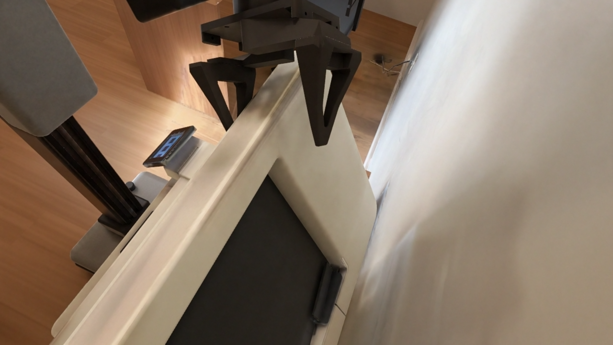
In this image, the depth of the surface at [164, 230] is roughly 21.0 cm.
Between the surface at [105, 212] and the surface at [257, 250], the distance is 113.5 cm.
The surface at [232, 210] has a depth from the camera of 22.4 cm.
